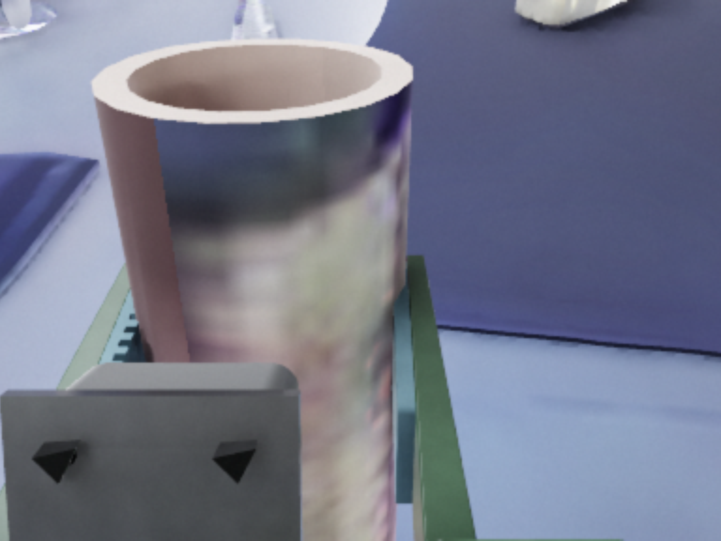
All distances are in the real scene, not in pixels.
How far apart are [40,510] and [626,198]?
16.01 inches

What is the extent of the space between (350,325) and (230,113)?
0.152 ft

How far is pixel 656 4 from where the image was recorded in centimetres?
67.0

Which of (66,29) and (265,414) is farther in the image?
(66,29)

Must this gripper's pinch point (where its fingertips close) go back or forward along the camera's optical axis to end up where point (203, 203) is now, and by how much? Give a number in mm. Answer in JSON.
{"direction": "back", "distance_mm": 52}

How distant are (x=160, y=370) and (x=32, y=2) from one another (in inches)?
29.51

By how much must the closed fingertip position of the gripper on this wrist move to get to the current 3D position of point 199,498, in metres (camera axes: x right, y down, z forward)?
(0.003, 0.014, -0.105)

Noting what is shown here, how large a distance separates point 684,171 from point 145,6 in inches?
18.93

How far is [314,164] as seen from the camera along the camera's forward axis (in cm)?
13.3

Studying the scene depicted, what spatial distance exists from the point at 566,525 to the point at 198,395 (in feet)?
0.78

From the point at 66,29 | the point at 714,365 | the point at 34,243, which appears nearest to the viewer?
the point at 714,365

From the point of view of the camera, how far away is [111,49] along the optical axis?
0.66 m

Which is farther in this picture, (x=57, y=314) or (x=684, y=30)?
(x=684, y=30)

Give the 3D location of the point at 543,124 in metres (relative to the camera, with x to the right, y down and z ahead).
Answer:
(0.110, -0.087, 0.516)

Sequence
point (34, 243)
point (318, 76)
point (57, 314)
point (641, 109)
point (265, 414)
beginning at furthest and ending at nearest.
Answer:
point (641, 109), point (34, 243), point (57, 314), point (318, 76), point (265, 414)

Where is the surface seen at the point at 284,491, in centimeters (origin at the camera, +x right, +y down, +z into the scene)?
(-0.7, 2.0, 7.9)

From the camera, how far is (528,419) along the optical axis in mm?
328

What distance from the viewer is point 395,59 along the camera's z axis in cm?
15.7

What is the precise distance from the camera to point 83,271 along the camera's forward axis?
42.4cm

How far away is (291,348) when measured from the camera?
0.15 metres

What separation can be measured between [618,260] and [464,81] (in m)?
0.21

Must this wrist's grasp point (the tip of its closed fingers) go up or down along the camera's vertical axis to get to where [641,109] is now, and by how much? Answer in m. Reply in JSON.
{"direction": "up", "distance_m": 0.106}

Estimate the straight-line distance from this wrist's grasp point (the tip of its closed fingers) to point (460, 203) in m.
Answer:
0.28

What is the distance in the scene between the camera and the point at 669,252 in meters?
0.41

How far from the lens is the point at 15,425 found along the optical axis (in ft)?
0.26

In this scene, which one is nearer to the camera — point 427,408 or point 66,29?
point 427,408

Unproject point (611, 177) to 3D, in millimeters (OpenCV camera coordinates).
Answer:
(135, -50, 463)
